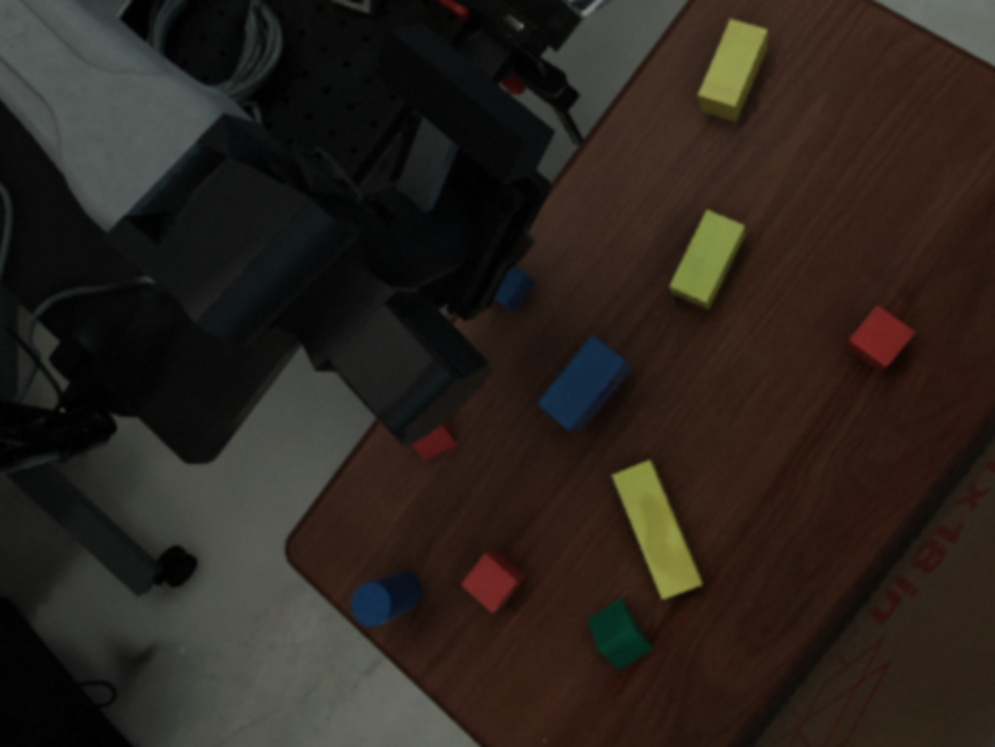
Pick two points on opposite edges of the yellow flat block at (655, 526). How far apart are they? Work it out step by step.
Real size ≈ 8.9 cm
Edge pixels: (631, 468), (683, 592)
Size in pixels = sqrt((683 - 631)^2 + (592 - 468)^2) = 134 px
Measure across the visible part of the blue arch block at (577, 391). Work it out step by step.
Real size ≈ 5.9 cm
Edge pixels: (555, 418), (611, 350)
Size in pixels = sqrt((611 - 555)^2 + (418 - 350)^2) = 88 px
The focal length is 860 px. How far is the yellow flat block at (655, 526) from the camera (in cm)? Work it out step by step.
Depth = focal length * real size / size in pixels = 860 * 8.9 / 134 = 57.1 cm
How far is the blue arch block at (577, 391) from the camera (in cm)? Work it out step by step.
Depth = focal length * real size / size in pixels = 860 * 5.9 / 88 = 57.7 cm
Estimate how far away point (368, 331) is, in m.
0.374
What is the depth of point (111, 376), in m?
0.715
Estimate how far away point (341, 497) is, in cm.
66.9
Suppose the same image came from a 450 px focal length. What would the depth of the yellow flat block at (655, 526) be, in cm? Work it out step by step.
Depth = focal length * real size / size in pixels = 450 * 8.9 / 134 = 29.9 cm
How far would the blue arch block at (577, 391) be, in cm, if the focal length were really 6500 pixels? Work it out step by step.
Depth = focal length * real size / size in pixels = 6500 * 5.9 / 88 = 435.8 cm
